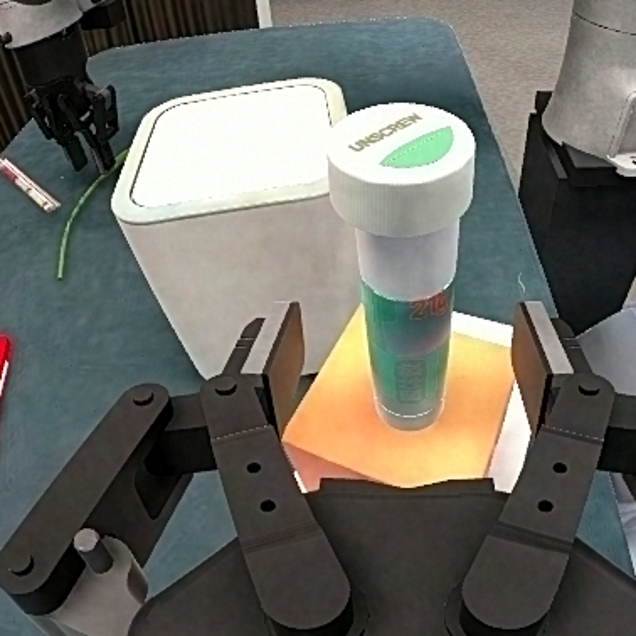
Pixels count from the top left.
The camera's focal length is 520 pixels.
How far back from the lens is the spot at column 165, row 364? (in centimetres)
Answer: 39.9 cm from the camera.
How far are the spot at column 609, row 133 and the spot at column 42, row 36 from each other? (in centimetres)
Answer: 56.1 cm or so.
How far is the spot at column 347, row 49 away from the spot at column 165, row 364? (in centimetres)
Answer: 59.1 cm
